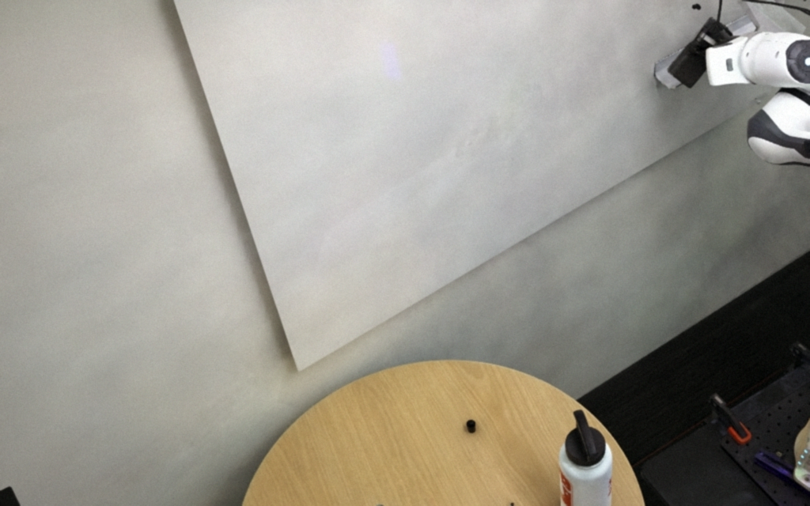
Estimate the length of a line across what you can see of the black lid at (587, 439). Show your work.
Actual span ≈ 6.6 cm
Opposite edges: (568, 434), (605, 445)
Apparent span = √((605 − 568)² + (445 − 434)²) = 39 px
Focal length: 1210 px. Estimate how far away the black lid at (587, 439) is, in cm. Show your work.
Depth = focal length × actual span ÷ apparent span = 1210 × 6.6 ÷ 39 = 204.8 cm
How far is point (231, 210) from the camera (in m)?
2.012
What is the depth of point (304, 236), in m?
2.112
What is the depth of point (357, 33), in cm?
188.3
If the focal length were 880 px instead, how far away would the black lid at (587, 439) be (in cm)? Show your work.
Depth = focal length × actual span ÷ apparent span = 880 × 6.6 ÷ 39 = 148.9 cm
